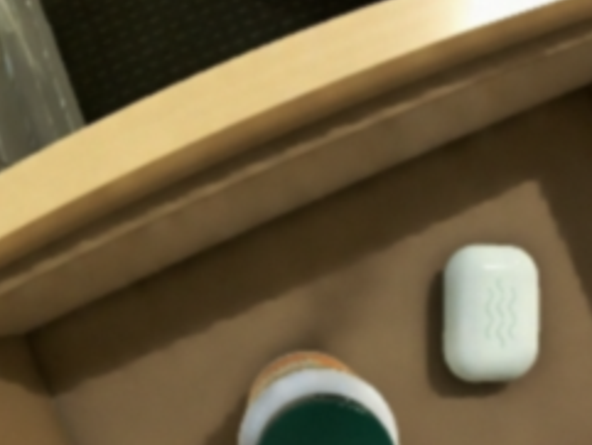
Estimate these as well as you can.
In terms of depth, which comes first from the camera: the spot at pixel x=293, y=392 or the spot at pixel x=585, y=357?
The spot at pixel x=293, y=392.

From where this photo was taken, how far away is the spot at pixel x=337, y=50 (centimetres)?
Approx. 15.2 cm.

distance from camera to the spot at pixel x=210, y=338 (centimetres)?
Approx. 24.9 cm.

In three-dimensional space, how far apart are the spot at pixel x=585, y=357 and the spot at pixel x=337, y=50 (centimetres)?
Approx. 20.1 cm.

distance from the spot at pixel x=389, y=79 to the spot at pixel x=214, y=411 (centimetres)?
Approx. 16.1 cm.

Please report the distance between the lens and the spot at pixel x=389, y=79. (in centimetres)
Approx. 16.9 cm.

